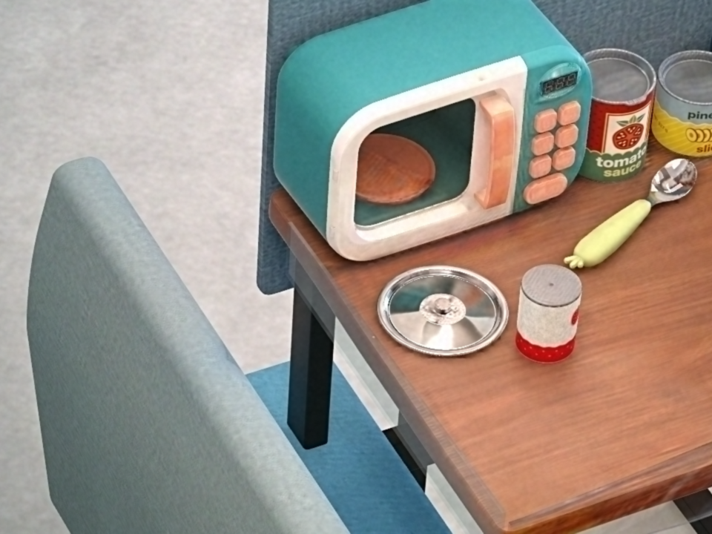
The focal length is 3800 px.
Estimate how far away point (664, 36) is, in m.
3.052
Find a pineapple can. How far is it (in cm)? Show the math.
Pixel: (693, 93)
Edges: (690, 157), (703, 50)
Span in the image = sqrt((703 - 690)**2 + (157 - 50)**2) = 108 px
Real span ~ 8.6 cm
Depth = focal length * real span / span in the image = 3800 * 8.6 / 108 = 302.6 cm
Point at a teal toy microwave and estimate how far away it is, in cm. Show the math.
Pixel: (391, 142)
Edges: (274, 170), (588, 69)
Span in the image = sqrt((588 - 274)**2 + (170 - 69)**2) = 330 px
Real span ~ 25.0 cm
Depth = focal length * real span / span in the image = 3800 * 25.0 / 330 = 287.9 cm
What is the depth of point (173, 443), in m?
2.708
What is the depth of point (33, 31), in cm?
413.2
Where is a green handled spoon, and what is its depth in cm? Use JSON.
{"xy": [680, 179], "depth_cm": 296.0}
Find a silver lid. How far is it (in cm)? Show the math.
Pixel: (460, 294)
Edges: (376, 310), (508, 310)
Span in the image = 508 - 376 = 132 px
Real span ~ 9.9 cm
Depth = focal length * real span / span in the image = 3800 * 9.9 / 132 = 285.0 cm
